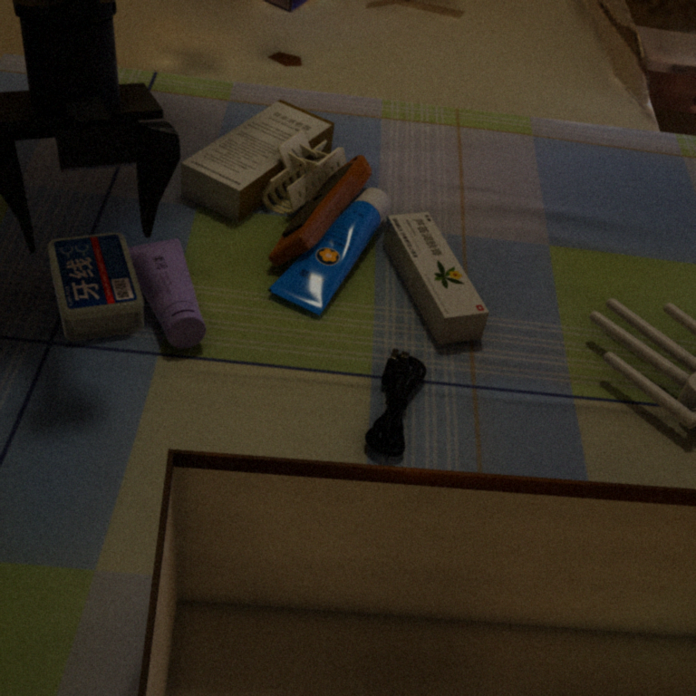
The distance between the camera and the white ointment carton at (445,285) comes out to 725mm.
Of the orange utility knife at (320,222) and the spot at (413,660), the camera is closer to the spot at (413,660).
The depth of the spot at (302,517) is 489mm.
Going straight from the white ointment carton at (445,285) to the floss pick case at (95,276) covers 256mm.
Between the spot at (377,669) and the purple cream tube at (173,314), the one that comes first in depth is the spot at (377,669).
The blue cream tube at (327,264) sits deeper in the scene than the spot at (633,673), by 211mm.
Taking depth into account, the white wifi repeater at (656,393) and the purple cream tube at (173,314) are 341mm apart.
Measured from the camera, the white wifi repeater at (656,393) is 674mm away.
